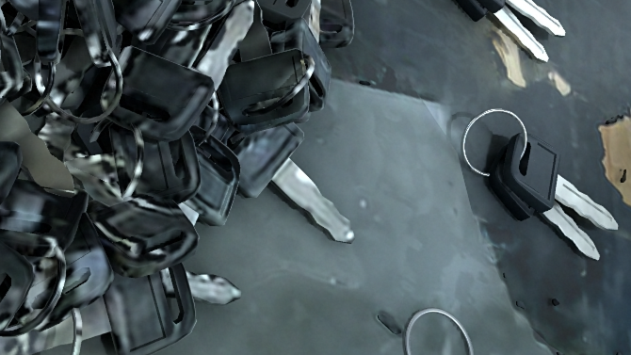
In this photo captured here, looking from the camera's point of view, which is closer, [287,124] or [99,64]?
[99,64]

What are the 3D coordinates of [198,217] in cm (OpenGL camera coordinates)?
(-3.2, -1.1, -23.9)

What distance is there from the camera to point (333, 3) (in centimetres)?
28.8

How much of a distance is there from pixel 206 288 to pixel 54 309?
0.162ft

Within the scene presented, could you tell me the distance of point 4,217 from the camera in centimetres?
19.5

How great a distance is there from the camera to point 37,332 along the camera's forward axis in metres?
0.20

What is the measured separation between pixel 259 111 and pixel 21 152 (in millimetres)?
65

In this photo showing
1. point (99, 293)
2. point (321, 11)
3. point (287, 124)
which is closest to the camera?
point (99, 293)

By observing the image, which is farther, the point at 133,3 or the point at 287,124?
the point at 287,124

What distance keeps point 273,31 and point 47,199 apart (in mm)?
96

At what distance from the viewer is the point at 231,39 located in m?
0.24

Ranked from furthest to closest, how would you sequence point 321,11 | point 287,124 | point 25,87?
point 321,11 > point 287,124 > point 25,87

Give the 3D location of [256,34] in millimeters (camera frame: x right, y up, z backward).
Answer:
(-17, 42, -252)

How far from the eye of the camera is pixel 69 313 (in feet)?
0.64

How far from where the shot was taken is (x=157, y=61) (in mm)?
225

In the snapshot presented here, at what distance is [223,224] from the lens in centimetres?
24.0

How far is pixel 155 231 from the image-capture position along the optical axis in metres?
0.21

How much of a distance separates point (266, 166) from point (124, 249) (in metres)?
0.06

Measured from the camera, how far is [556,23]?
0.35 m

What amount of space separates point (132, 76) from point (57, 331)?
0.07m

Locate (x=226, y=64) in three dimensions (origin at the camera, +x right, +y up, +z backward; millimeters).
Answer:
(-25, 32, -244)

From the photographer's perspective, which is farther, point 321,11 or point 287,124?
point 321,11

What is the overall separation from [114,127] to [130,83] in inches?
0.50
